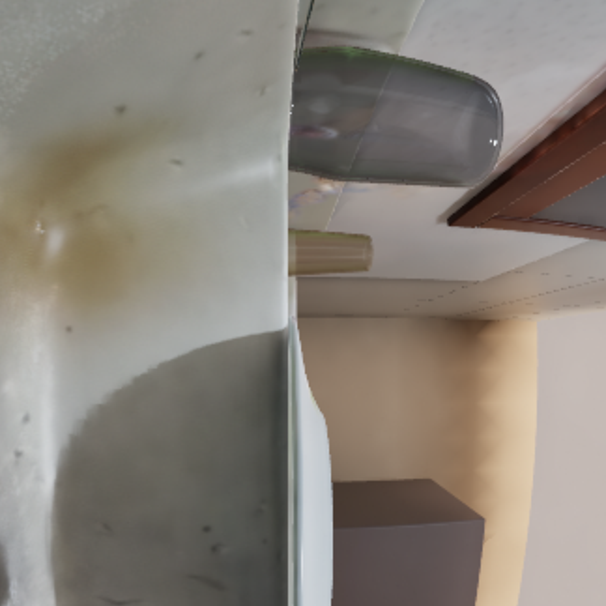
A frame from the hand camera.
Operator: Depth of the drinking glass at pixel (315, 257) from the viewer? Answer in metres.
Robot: 0.644 metres.
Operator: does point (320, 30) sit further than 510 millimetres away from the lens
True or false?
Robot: False.
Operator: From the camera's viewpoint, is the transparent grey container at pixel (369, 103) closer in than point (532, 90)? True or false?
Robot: True.
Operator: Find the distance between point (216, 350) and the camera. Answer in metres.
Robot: 0.207 metres.
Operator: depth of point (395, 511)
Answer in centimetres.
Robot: 180.2 centimetres.
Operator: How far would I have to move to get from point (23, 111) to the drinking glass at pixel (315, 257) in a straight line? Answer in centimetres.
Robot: 53.3 centimetres.
